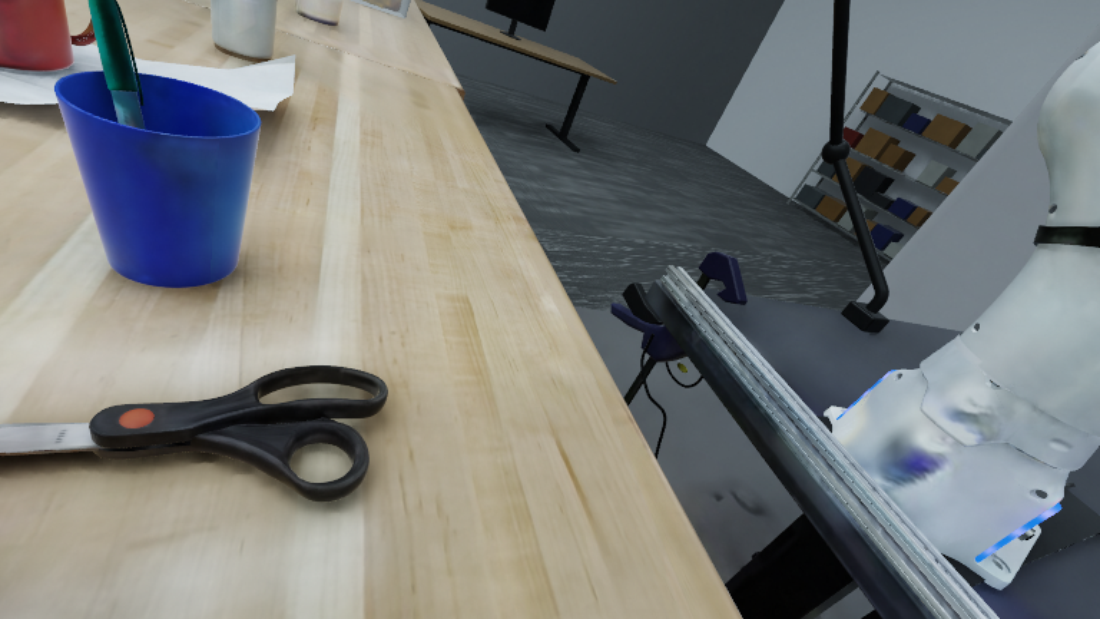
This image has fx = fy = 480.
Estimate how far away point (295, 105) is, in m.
0.563
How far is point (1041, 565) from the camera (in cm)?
43.7
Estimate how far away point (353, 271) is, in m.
0.345
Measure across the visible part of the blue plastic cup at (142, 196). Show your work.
Real size ≈ 11.5 cm
Edge pixels: (129, 279), (162, 76)
Apparent size = √((162 − 129)² + (279 − 76)²) = 206 px
